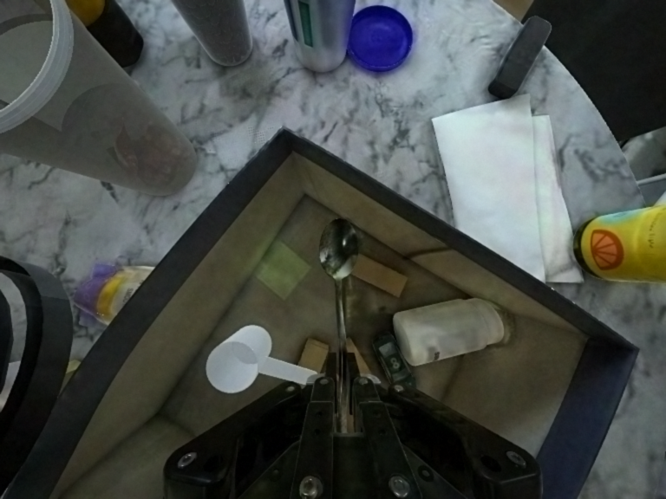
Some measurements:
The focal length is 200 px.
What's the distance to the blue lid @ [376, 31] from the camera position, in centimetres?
About 25.9 centimetres from the camera.
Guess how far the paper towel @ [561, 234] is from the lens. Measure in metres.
That's 0.251 metres.
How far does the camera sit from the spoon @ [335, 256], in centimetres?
About 16.1 centimetres.
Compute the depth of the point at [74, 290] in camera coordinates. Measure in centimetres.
Depth: 23.0 centimetres.
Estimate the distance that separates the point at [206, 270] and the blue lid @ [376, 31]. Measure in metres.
Around 0.357 metres.
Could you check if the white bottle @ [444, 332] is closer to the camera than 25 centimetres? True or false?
true
